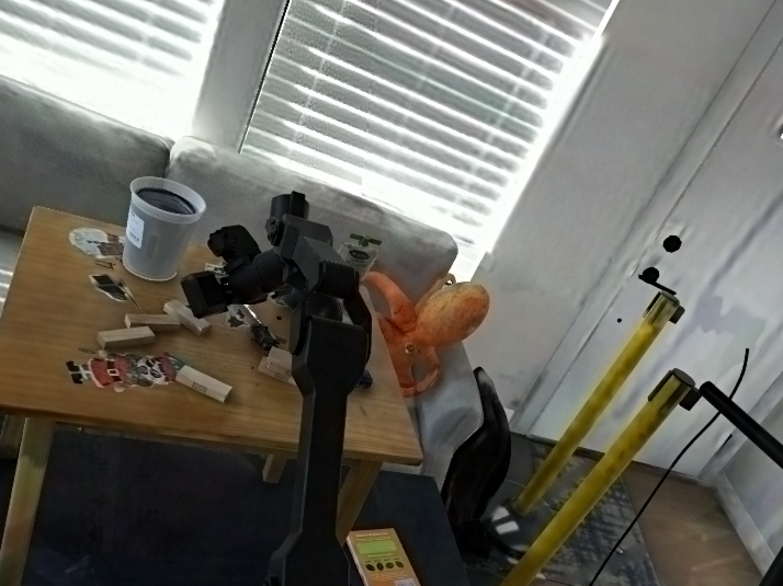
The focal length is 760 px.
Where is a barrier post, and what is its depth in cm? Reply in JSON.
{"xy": [509, 527], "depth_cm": 258.3}
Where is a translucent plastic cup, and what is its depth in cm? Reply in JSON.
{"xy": [148, 251], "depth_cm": 121.9}
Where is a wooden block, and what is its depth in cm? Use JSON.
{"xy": [117, 335], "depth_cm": 109.1}
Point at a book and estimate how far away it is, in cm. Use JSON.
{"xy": [379, 555], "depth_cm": 172.2}
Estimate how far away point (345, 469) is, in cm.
191.5
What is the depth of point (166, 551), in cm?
149.4
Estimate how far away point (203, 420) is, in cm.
105.3
